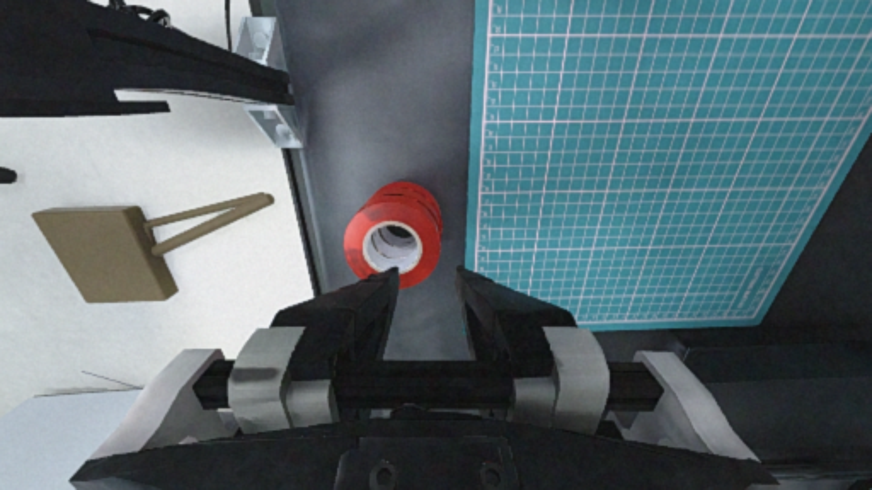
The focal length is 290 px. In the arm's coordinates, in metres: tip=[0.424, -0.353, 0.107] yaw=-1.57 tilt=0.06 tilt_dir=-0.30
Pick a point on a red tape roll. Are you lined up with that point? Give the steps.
Red tape roll: pixel (382, 208)
Going straight down, the gripper lands at: (429, 259)
Error right in the picture ≈ -0.027 m
Error up in the picture ≈ 0.034 m
Picture right, in the arm's axes = (cos(yaw), sin(yaw)) = (cos(-1.57), sin(-1.57)) = (0.001, -1.000)
Picture up, in the arm's axes = (-sin(yaw), cos(yaw)) = (1.000, 0.001)
Move = error right · picture right + error up · picture up = -0.027 · (0.001, -1.000) + 0.034 · (1.000, 0.001) = (0.034, 0.027) m
Goal = tip + move = (0.424, -0.353) + (0.034, 0.027) = (0.458, -0.326) m
Length of the move = √(0.034² + 0.027²) = 0.043 m
Lined up (within 0.02 m)? 0.043 ≥ 0.02, so no
